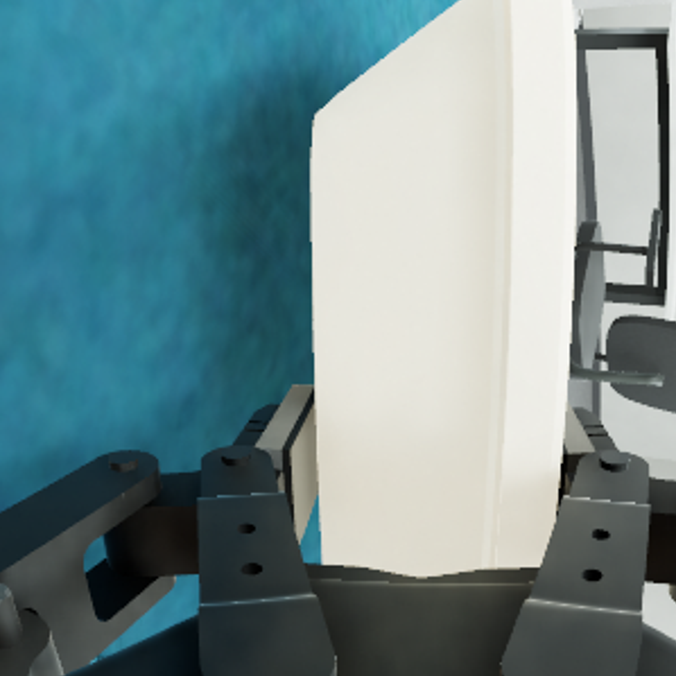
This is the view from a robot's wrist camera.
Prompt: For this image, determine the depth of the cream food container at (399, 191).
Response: About 11.4 centimetres

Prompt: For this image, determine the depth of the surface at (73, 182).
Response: About 13.0 centimetres

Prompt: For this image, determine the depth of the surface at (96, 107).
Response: About 13.1 centimetres

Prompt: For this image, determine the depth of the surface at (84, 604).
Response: About 9.3 centimetres

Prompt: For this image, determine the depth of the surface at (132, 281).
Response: About 14.9 centimetres

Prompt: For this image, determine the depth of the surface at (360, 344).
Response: About 12.7 centimetres

